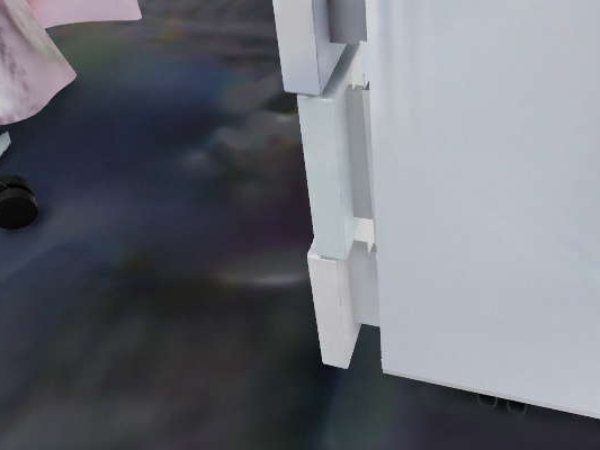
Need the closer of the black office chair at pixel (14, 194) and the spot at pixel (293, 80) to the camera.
The spot at pixel (293, 80)
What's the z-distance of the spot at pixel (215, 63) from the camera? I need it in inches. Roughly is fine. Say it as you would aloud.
Forty-nine inches
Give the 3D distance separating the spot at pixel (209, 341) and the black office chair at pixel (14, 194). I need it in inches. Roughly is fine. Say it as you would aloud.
Fifteen inches
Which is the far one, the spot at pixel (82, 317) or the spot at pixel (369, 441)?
The spot at pixel (82, 317)
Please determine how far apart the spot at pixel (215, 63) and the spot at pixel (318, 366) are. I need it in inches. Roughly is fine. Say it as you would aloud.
Twenty-eight inches
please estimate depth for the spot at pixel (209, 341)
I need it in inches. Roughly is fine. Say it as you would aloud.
Thirty inches
